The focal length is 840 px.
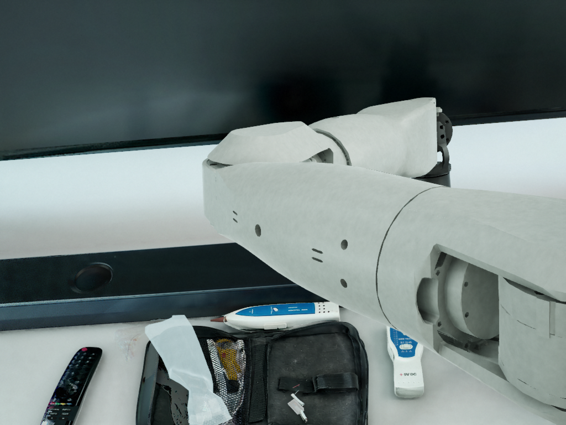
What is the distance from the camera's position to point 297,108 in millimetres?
1337

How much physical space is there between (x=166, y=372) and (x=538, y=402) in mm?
814

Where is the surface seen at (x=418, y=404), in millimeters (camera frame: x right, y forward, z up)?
(189, 1173, -269)

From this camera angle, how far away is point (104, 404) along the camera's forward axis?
1.228 m

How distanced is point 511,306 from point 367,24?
0.815 metres

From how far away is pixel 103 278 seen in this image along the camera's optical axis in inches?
53.42

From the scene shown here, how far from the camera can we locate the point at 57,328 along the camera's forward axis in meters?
1.355

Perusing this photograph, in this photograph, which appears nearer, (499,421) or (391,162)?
(391,162)

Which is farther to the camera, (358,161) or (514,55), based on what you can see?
(514,55)

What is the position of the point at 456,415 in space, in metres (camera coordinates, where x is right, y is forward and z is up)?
(0.239, 1.153, -0.279)

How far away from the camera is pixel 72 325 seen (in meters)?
1.350

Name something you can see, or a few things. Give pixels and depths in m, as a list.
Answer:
- black remote control (66, 405): 1.195 m
- black open tool pouch (336, 349): 1.255 m

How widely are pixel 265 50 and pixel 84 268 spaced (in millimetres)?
460

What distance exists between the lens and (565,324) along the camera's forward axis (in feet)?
1.535

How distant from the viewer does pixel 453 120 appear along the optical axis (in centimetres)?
134.8

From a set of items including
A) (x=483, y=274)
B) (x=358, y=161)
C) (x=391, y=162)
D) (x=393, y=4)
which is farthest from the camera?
(x=393, y=4)

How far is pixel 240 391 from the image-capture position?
1196mm

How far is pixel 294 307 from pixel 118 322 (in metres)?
0.287
